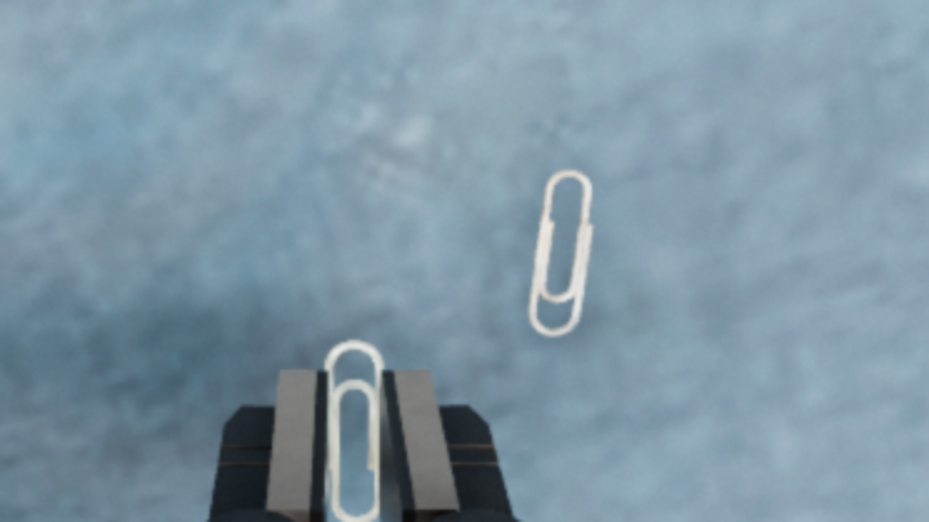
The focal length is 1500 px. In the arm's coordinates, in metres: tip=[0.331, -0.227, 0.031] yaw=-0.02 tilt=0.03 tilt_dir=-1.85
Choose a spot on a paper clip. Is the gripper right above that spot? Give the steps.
Paper clip: at (578, 268)
Where the gripper would land: (349, 318)
Offset right in the picture ≈ 0.036 m
Offset up in the picture ≈ 0.009 m
Picture right, in the arm's axes = (cos(yaw), sin(yaw)) = (cos(-0.02), sin(-0.02)) = (1.000, -0.020)
Picture up, in the arm's axes = (-sin(yaw), cos(yaw)) = (0.020, 1.000)
Move = offset right * picture right + offset up * picture up = 0.036 * (1.000, -0.020) + 0.009 * (0.020, 1.000) = (0.036, 0.008) m
Target = tip + move = (0.331, -0.227) + (0.036, 0.008) = (0.367, -0.219) m
Length of the move = sqrt(0.036^2 + 0.008^2) = 0.037 m
Lined up (within 0.02 m)? 0.037 >= 0.02, so no
